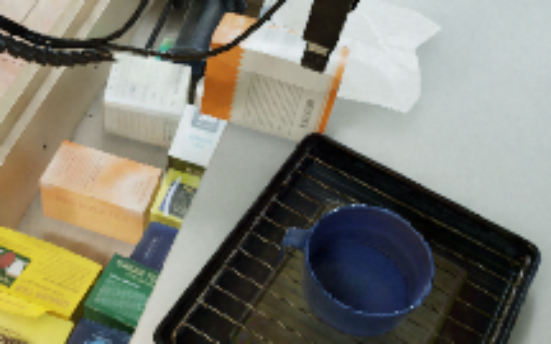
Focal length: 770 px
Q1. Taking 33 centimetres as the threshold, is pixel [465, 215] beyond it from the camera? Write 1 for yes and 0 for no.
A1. 1

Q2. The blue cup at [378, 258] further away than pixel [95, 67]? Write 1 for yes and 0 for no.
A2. 0

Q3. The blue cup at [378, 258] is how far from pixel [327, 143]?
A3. About 14.4 centimetres

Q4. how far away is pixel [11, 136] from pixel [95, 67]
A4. About 22.1 centimetres

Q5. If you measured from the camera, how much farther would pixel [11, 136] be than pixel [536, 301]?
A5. About 12.2 centimetres

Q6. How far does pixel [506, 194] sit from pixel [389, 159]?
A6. About 12.5 centimetres

